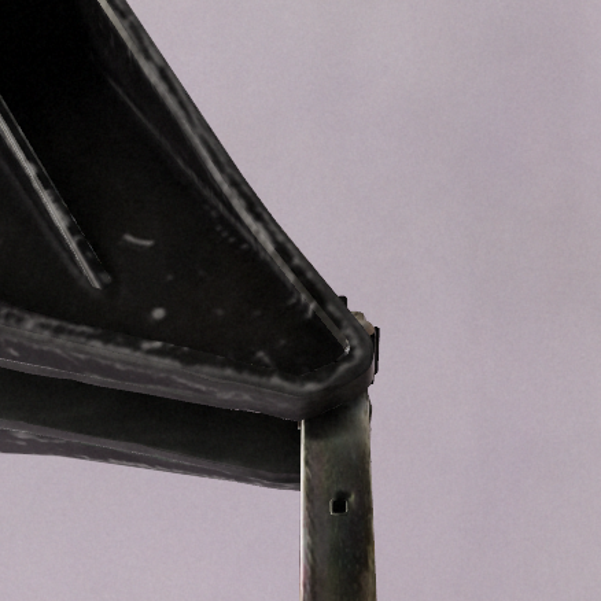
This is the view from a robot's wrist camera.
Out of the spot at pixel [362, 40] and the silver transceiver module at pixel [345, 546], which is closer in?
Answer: the silver transceiver module at pixel [345, 546]
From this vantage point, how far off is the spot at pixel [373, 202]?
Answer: around 68.8 cm
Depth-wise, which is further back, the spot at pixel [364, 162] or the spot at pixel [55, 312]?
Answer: the spot at pixel [364, 162]
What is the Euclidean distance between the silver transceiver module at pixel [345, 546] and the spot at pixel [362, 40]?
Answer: around 57.6 cm
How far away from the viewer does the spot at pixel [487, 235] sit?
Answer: around 69.1 cm
